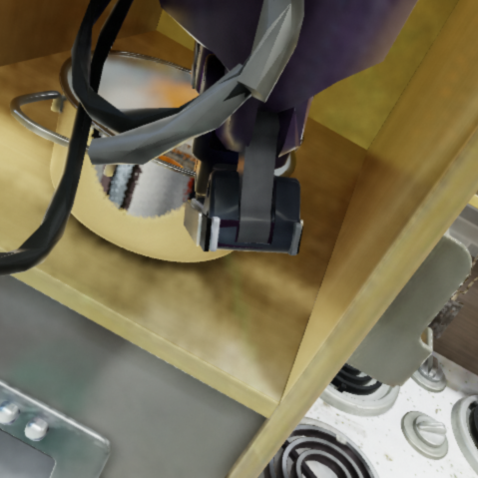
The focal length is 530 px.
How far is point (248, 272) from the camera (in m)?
0.30
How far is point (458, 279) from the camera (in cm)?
20.7
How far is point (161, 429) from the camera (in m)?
0.28
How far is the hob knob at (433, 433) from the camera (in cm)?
51.6
